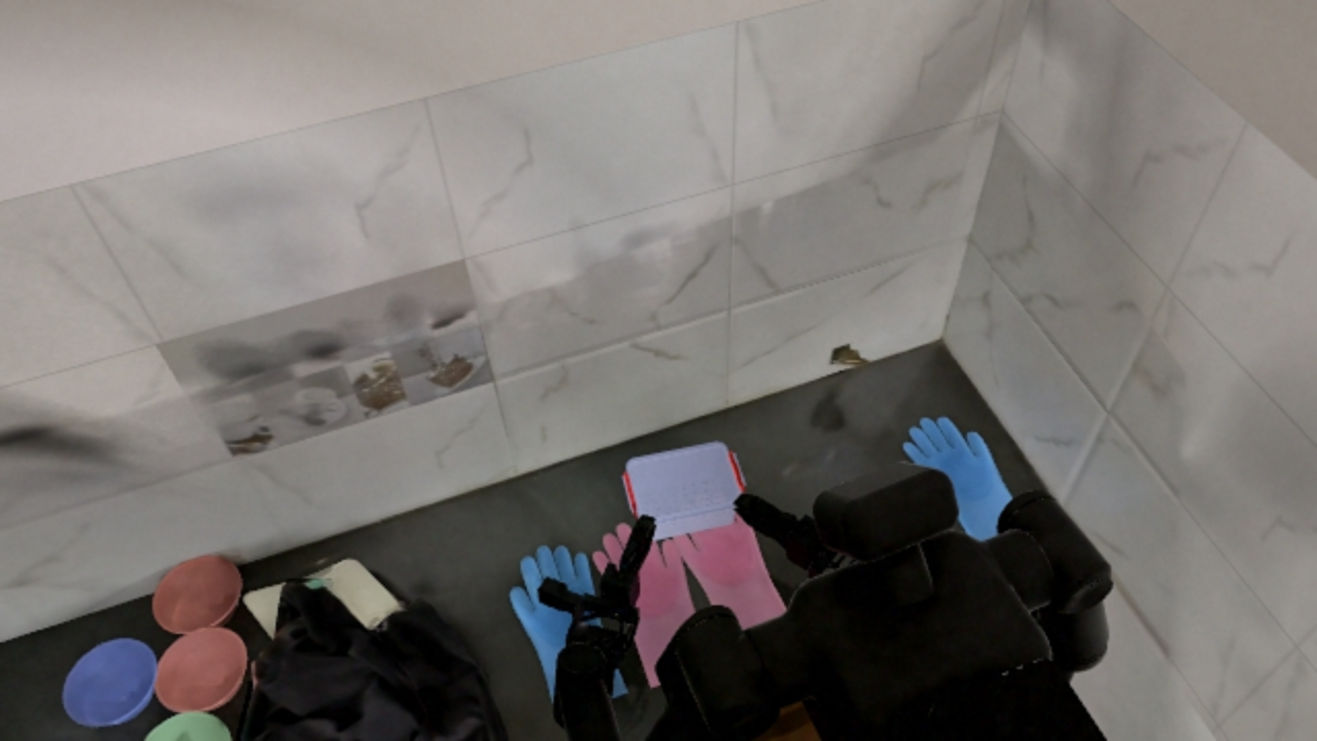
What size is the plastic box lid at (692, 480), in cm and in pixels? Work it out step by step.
Real span ~ 18.9 cm
Edge pixels: (634, 493), (734, 472)
Span in pixels = sqrt((734 - 634)**2 + (493 - 472)**2) = 102 px
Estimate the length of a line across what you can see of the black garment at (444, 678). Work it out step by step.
Real span ~ 10.8 cm
Edge pixels: (419, 693), (476, 660)
Span in pixels = sqrt((476 - 419)**2 + (693 - 660)**2) = 66 px
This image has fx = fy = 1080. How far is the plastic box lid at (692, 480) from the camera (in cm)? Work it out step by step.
Depth = focal length * real span / span in pixels = 1080 * 18.9 / 102 = 200.1 cm
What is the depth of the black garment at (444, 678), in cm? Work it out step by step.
Depth = focal length * real span / span in pixels = 1080 * 10.8 / 66 = 176.7 cm
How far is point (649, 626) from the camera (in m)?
1.92
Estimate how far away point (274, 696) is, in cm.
178.1
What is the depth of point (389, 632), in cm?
188.4
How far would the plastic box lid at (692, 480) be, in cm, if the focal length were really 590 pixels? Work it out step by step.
Depth = focal length * real span / span in pixels = 590 * 18.9 / 102 = 109.3 cm
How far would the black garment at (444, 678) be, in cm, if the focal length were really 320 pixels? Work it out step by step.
Depth = focal length * real span / span in pixels = 320 * 10.8 / 66 = 52.4 cm
